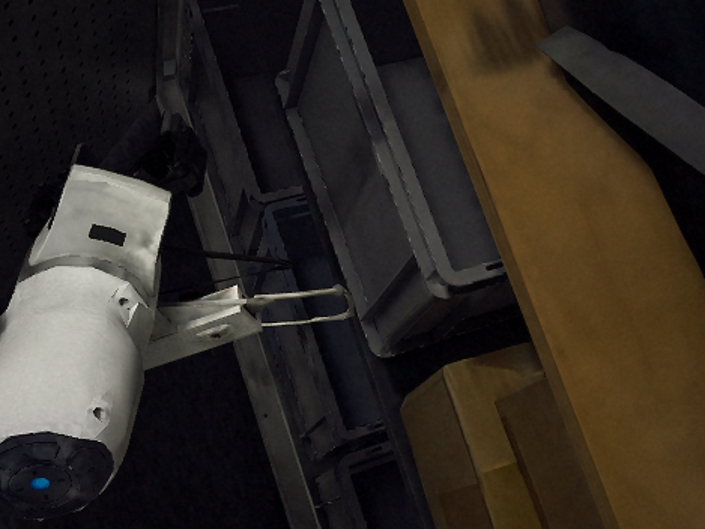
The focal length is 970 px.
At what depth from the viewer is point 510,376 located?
3.267 ft

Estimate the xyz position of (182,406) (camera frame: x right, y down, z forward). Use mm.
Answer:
(-319, 267, 1841)

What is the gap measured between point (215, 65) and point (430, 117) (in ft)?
1.623

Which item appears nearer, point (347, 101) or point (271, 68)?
point (347, 101)

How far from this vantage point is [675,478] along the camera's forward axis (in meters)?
0.675

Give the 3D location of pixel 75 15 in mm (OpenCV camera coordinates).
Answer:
(-385, -347, 1375)

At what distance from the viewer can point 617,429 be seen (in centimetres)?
67.8

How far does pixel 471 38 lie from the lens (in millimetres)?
756

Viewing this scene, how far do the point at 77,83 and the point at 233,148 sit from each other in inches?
10.50

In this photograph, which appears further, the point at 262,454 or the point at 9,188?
the point at 262,454

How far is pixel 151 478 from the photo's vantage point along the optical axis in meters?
1.791

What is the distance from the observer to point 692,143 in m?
0.668

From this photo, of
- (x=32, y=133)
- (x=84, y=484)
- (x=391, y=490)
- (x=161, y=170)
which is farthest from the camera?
(x=391, y=490)

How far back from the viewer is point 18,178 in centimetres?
154.5

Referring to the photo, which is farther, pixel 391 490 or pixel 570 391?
pixel 391 490

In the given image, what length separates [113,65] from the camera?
5.358 feet

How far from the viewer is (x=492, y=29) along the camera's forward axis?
0.763m

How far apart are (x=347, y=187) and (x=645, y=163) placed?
44.6 cm

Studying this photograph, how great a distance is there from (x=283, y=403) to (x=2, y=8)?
0.901 meters

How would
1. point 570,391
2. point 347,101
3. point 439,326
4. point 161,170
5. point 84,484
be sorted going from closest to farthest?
point 84,484 → point 570,391 → point 161,170 → point 347,101 → point 439,326

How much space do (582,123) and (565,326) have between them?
0.547 ft

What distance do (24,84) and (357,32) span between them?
616 mm

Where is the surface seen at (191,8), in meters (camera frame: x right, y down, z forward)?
(-0.271, -0.433, 1.655)
